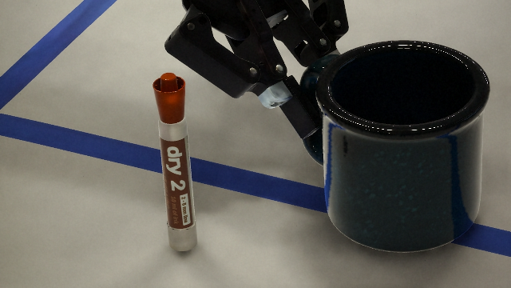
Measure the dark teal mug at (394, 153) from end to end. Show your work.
Actual span: about 13.2 cm
Opposite edges: (394, 40), (394, 252)
Span in pixels = 252 - 40 = 212 px
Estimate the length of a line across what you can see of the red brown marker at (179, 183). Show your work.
Actual span: about 1.7 cm
Opposite edges: (163, 185), (192, 182)
Span in pixels = sqrt((192 - 163)^2 + (185 - 182)^2) = 29 px
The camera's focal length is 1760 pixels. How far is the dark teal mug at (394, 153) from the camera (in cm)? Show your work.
Distance = focal length * actual span / span in pixels = 1760 * 13.2 / 212 = 109.6 cm
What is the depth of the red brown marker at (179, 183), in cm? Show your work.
Distance = focal length * actual span / span in pixels = 1760 * 1.7 / 29 = 103.2 cm
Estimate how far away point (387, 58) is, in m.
1.087
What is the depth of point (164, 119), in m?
1.025
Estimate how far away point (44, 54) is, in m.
1.278
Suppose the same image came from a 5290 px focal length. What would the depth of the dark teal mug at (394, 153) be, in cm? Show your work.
Distance = focal length * actual span / span in pixels = 5290 * 13.2 / 212 = 329.4 cm
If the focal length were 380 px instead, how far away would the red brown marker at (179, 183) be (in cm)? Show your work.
Distance = focal length * actual span / span in pixels = 380 * 1.7 / 29 = 22.3 cm
